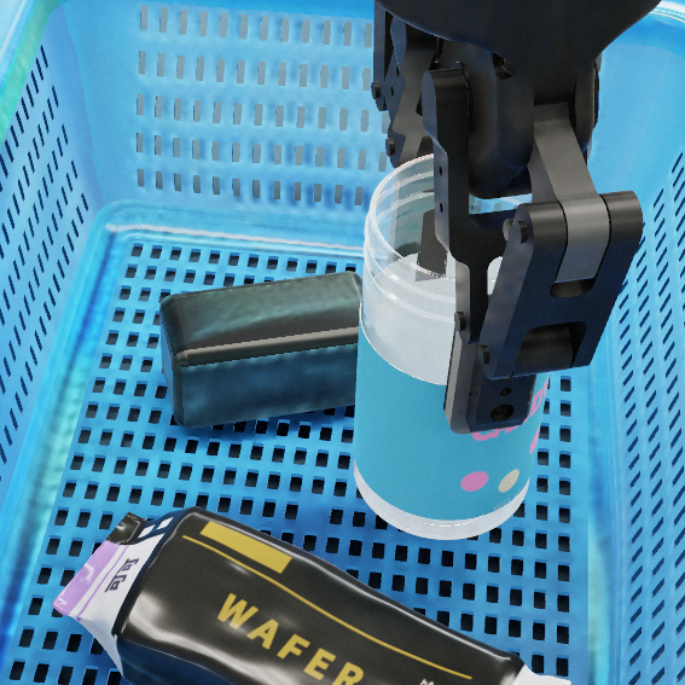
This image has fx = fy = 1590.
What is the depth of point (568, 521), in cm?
52.4
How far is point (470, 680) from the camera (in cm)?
43.1
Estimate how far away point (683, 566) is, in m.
0.445
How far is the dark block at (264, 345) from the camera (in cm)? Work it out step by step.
Actual span ≈ 4.6 cm
Opposite edges: (256, 282), (274, 416)
Span in the image = sqrt((274 - 256)^2 + (416 - 282)^2) = 135 px
Distance = focal length * actual span / span in the image = 1590 * 4.6 / 135 = 54.2 cm
